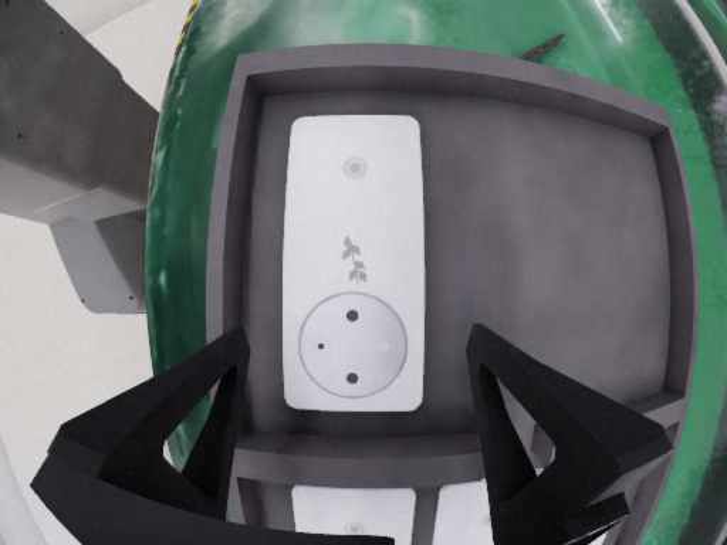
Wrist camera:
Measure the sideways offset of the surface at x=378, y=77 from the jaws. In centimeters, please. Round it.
1 cm to the right
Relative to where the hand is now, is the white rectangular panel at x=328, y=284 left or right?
left
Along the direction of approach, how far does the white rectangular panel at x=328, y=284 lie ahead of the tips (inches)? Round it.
2 in
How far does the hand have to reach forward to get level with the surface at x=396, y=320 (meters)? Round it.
0.03 m
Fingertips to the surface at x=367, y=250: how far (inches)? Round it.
2 in
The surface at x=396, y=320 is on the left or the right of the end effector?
right
